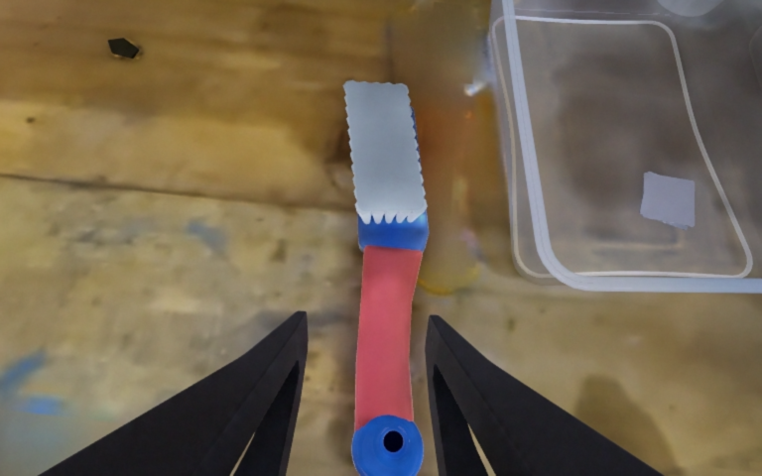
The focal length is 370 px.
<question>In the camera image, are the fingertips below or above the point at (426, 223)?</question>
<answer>In the camera image, the fingertips are below the point at (426, 223).</answer>
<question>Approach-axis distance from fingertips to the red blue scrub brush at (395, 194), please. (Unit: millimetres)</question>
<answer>The red blue scrub brush: 39 mm.</answer>
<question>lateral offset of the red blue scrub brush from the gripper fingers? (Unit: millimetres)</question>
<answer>That's 10 mm to the right.</answer>
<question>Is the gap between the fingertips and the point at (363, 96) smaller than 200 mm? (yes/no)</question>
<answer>Yes.</answer>
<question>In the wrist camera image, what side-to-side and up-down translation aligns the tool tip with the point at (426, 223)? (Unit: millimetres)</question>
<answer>Move 24 mm to the right and 12 mm up to align with the point at (426, 223).</answer>
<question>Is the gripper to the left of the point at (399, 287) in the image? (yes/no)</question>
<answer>Yes.</answer>
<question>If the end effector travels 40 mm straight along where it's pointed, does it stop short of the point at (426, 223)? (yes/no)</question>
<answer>Yes.</answer>
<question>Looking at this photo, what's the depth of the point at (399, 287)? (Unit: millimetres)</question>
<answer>146 mm.</answer>
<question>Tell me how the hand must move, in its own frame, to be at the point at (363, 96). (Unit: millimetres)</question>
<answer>The fingertips will meet the point at (363, 96) after a gripper-frame move of 2 mm to the left, 61 mm up and 70 mm forward.</answer>
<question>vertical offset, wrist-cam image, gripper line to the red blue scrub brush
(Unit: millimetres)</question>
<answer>A correction of 30 mm up.</answer>
